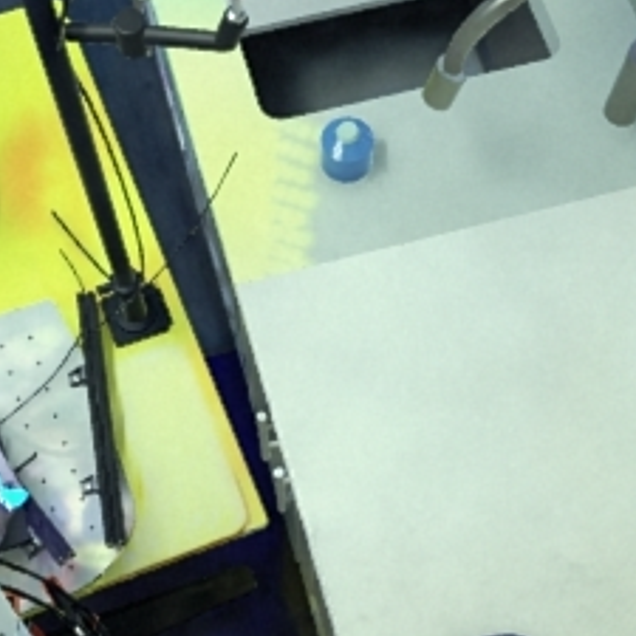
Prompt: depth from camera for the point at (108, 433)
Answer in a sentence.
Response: The point at (108, 433) appears at a camera distance of 1.29m.

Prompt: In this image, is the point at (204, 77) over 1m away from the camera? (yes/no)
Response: Yes.

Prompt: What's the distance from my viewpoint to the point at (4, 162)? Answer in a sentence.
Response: The point at (4, 162) appears at a camera distance of 1.52m.

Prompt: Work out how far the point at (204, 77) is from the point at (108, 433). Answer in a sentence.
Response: Measured point to point, the point at (204, 77) and the point at (108, 433) are 0.50m apart.

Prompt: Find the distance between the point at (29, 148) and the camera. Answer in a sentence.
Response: Measured from the camera, the point at (29, 148) is 1.54m away.

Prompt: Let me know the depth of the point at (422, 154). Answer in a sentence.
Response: The point at (422, 154) lies at roughly 1.37m from the camera.

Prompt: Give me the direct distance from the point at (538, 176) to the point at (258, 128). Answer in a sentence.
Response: As the crow flies, the point at (538, 176) to the point at (258, 128) is 0.37m.

